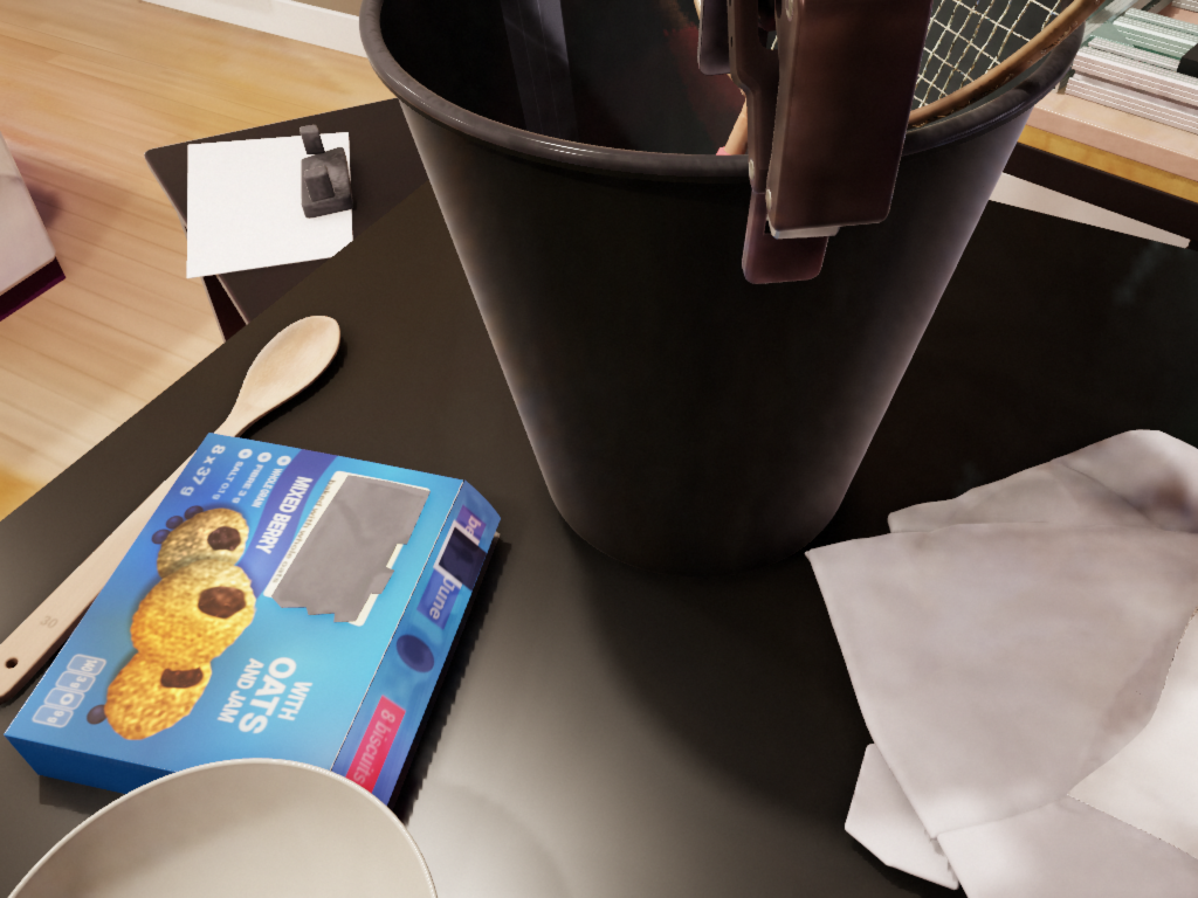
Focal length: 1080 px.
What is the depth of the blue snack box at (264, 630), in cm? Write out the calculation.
True size: about 17.3 cm
Endpoints: (95, 598), (448, 666)
Apparent size = sqrt((448 - 95)^2 + (666 - 598)^2) = 359 px
Distance = focal length * true size / apparent size = 1080 * 17.3 / 359 = 52.0 cm
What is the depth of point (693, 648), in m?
0.529
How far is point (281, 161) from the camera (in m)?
1.466
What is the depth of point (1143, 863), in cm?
39.7
